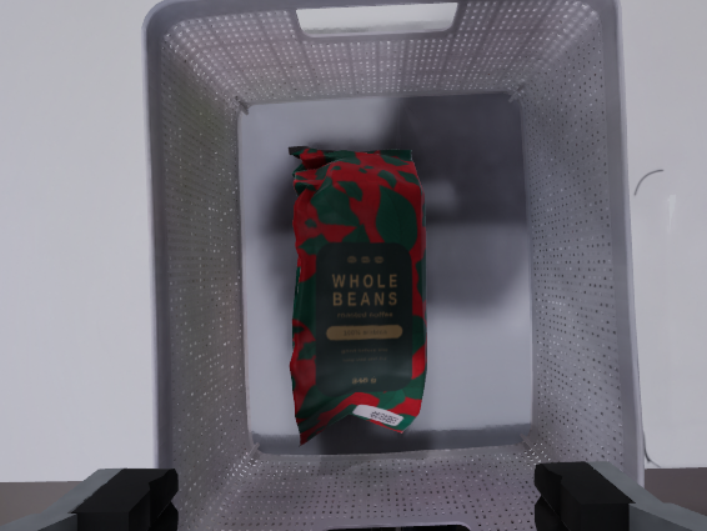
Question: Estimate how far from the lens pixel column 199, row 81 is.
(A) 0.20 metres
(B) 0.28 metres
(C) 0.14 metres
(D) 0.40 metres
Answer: B

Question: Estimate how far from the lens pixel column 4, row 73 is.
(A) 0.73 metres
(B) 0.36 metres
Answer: B

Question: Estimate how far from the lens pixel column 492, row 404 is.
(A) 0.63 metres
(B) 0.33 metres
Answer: B

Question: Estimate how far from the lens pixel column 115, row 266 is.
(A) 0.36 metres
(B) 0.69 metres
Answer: A

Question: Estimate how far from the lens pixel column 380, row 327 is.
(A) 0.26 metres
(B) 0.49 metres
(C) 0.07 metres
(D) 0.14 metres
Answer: A

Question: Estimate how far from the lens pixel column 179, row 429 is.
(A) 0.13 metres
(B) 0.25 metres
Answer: B

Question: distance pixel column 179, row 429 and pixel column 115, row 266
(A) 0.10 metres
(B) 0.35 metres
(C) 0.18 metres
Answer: C

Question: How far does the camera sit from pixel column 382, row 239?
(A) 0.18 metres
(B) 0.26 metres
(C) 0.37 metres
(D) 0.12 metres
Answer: B

